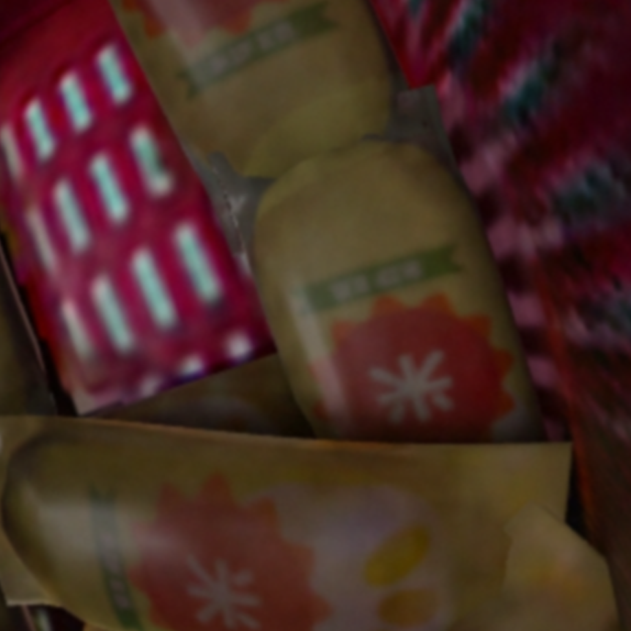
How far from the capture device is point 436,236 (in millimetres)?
79

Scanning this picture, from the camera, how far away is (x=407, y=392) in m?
0.08

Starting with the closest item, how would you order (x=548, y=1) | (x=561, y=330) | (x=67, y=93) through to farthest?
(x=548, y=1) → (x=561, y=330) → (x=67, y=93)

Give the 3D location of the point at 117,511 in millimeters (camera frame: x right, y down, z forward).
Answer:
(-31, 29, 71)

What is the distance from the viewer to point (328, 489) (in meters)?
0.07

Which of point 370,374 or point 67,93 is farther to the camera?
point 67,93

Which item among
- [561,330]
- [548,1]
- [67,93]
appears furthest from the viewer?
[67,93]

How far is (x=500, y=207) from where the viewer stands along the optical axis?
74 mm

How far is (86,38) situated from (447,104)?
8.9cm

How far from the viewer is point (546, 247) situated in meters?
0.06

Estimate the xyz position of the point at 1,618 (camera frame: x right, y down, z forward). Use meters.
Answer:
(-0.086, 0.078, 0.104)

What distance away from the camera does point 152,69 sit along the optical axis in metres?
0.08

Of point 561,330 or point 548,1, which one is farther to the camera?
point 561,330

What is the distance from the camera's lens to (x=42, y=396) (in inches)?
3.94

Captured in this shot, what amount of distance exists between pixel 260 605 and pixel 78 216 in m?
0.09

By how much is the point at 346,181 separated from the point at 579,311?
0.04 m

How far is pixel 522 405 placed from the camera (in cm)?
8.1

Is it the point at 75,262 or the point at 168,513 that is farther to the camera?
the point at 75,262

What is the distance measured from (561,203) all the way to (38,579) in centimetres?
10.4

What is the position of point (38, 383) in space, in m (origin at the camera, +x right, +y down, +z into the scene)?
(-0.060, 0.014, 0.100)

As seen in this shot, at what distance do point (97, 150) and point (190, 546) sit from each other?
8.6 centimetres

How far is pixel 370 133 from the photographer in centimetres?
8.3

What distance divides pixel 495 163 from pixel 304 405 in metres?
0.05
